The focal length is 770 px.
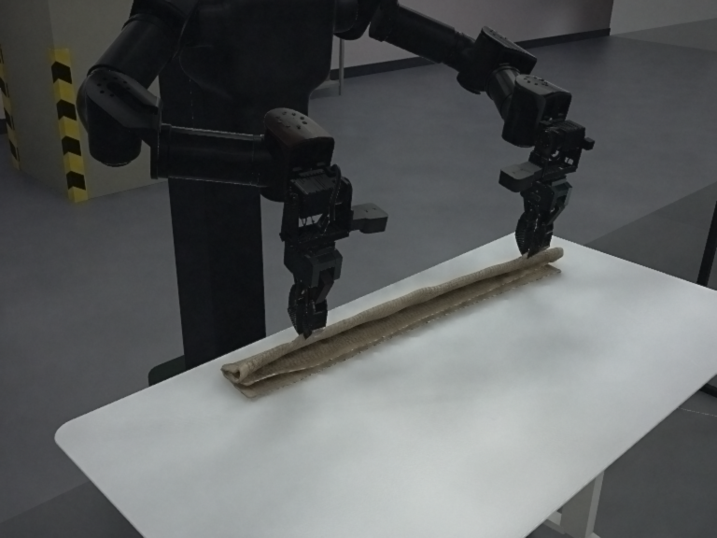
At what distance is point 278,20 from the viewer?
4.652 ft

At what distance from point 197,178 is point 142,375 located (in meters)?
1.694

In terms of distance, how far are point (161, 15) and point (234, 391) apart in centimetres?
62.2

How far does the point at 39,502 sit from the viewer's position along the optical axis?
6.866ft

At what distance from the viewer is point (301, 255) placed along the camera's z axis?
1145 mm

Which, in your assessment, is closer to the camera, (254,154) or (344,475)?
(344,475)

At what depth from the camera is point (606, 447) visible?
110.8 cm

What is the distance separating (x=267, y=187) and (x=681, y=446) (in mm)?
1811

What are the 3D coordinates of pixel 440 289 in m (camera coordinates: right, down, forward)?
(0.152, 0.037, 1.429)

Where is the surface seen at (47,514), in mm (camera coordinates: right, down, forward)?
(-829, 653, 2052)

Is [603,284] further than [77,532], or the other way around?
[77,532]

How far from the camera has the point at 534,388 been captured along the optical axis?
4.082 feet

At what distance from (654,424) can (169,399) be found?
2.438 ft

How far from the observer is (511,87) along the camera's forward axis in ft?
4.999

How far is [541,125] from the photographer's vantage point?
1.407 m

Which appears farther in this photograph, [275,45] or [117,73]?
[275,45]

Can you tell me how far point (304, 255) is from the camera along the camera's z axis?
1136mm
